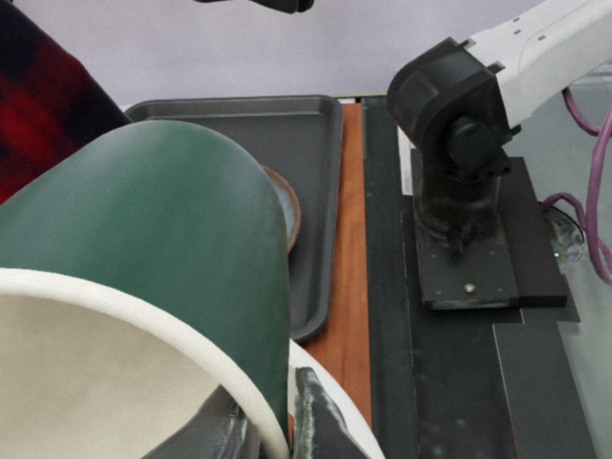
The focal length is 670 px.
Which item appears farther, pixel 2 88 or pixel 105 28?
pixel 105 28

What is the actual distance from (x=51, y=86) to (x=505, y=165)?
0.32 meters

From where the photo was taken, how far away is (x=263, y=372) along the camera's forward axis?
4.59 inches

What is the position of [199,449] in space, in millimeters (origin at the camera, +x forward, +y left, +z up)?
(95, 15, -31)

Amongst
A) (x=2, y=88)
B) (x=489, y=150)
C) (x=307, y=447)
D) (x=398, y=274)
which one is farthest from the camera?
(x=398, y=274)

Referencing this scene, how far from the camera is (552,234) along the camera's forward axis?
1.894 feet

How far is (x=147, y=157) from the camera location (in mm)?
156

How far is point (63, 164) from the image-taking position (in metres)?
0.16

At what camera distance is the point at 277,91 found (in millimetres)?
849

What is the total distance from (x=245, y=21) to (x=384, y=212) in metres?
0.32

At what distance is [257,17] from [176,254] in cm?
71.1

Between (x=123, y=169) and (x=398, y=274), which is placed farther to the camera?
(x=398, y=274)

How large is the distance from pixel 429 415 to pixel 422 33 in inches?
19.36

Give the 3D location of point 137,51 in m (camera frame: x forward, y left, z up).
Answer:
(0.819, 0.206, 0.219)

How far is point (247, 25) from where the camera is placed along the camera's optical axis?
792 mm

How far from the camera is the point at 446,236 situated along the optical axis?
54.4 centimetres

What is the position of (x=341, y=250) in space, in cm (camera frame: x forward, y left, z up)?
(58.8, -3.1, -1.8)

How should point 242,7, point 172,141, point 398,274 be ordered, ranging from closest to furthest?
point 172,141, point 398,274, point 242,7

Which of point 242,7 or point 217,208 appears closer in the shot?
point 217,208

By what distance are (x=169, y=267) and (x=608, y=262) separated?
0.45 meters

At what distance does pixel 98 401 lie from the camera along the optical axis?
18.6 centimetres

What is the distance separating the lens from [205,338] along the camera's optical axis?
0.10 m

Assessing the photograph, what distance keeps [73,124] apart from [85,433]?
0.28 meters
